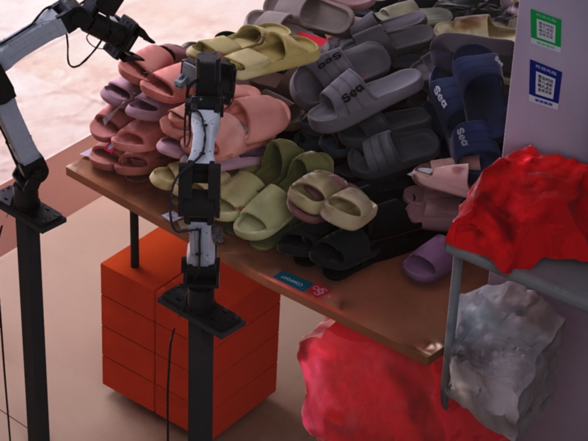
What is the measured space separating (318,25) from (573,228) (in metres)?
1.36

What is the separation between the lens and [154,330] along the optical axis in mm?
4892

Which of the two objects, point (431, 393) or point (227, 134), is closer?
point (431, 393)

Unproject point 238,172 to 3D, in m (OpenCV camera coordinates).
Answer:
(-0.139, -0.118, 4.498)

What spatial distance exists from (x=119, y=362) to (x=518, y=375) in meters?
1.49

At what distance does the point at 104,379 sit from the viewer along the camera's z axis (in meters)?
5.13

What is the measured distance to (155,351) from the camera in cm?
493.9

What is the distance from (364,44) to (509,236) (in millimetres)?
1063

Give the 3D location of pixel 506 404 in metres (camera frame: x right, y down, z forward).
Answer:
(0.462, 0.401, 3.937)

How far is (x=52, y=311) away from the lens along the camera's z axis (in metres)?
5.48

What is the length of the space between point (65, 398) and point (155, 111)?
1.01m

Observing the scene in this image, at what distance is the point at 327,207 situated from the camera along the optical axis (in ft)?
13.80

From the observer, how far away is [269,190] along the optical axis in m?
4.38

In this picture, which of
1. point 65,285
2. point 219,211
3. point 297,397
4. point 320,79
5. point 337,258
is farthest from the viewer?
point 65,285

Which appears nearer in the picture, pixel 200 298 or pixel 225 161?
pixel 200 298

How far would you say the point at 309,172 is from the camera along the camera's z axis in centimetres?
439.5

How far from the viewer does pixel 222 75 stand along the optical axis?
418.0 cm
